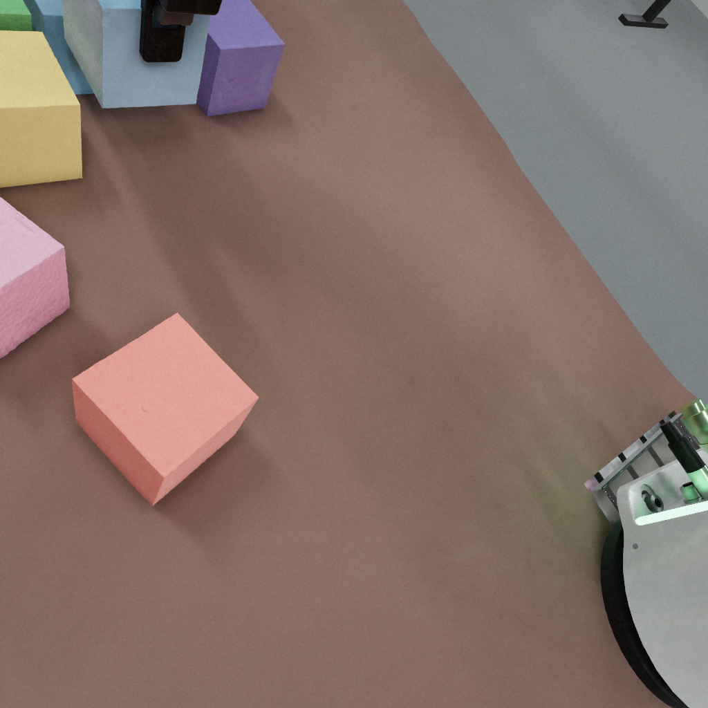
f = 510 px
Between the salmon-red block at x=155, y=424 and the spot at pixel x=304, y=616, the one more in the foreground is the salmon-red block at x=155, y=424.
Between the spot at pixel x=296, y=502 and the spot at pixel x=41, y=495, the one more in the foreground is the spot at pixel x=41, y=495.
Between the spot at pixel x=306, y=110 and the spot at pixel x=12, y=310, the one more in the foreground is the spot at pixel x=12, y=310.
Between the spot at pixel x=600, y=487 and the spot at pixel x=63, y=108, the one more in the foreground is the spot at pixel x=63, y=108.
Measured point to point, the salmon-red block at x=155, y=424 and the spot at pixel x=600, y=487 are 33.8 centimeters apart.
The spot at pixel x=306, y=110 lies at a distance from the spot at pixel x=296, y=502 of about 35.8 centimeters.
